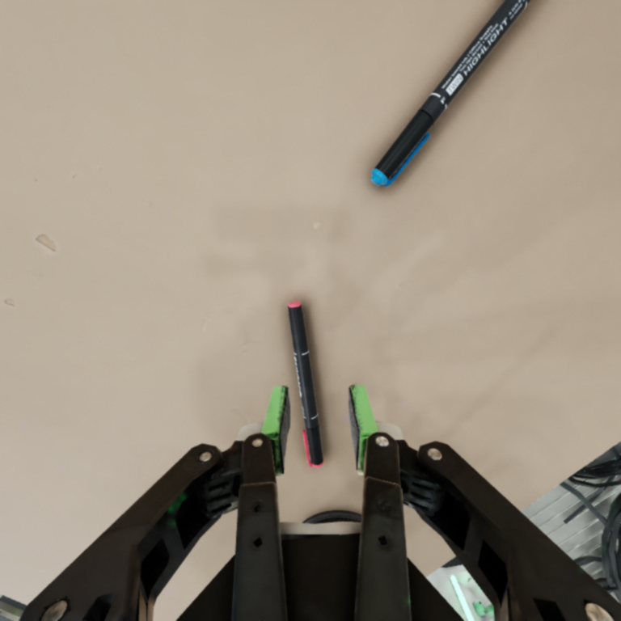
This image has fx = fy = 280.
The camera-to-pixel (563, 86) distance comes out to 14.5 cm.
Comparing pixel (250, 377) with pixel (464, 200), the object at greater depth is pixel (250, 377).
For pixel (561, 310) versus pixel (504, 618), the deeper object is pixel (561, 310).
